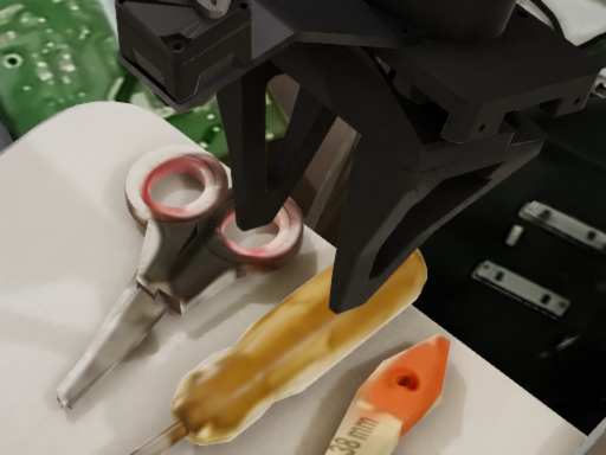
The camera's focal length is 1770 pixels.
the spot at <588, 410> distance from viewpoint (centimetres) ... 139.9
the paint brush @ <421, 365> distance from viewpoint (centimetres) ... 59.5
the yellow handled screwdriver @ <278, 366> distance from viewpoint (centimetres) ... 58.0
the spot at <586, 88> distance from viewpoint (centimetres) ... 50.2
the spot at <291, 166> distance from viewpoint (centimetres) ... 56.1
the spot at <250, 72> distance from viewpoint (centimetres) ... 51.6
